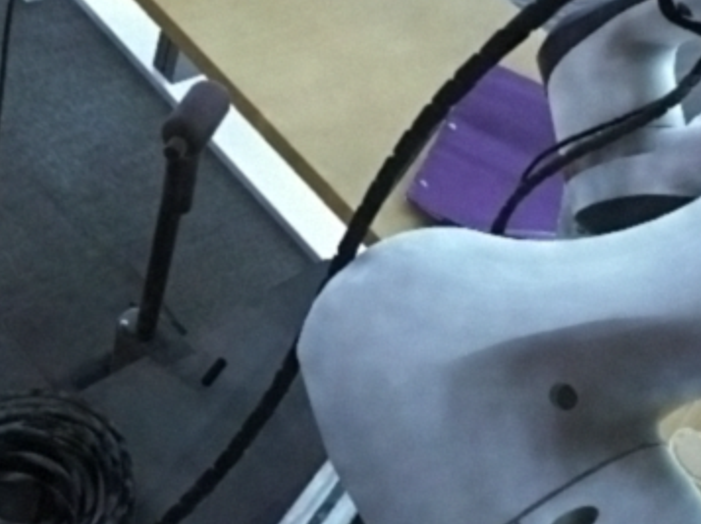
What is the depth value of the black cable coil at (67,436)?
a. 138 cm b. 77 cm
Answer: b.
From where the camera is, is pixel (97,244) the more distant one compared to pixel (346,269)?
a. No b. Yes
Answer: b.
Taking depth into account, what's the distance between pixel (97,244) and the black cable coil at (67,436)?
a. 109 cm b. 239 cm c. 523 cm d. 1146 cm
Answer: a.
